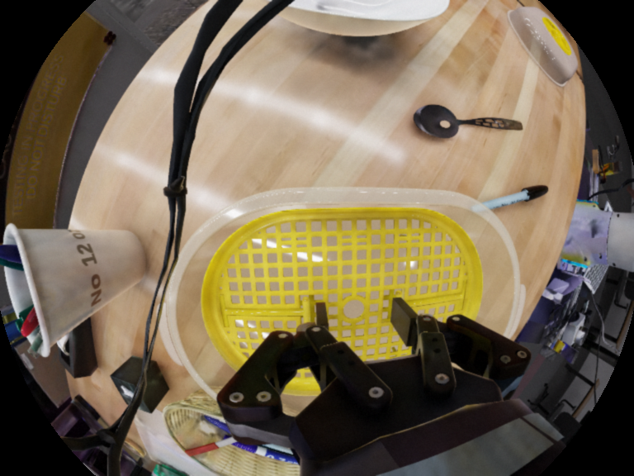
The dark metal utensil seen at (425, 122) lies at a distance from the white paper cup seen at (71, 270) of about 29.5 centimetres.
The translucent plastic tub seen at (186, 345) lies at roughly 12.0 centimetres from the camera.
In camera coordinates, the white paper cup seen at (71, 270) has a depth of 8.1 centimetres.
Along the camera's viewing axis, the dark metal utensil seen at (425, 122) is 16.4 centimetres out.
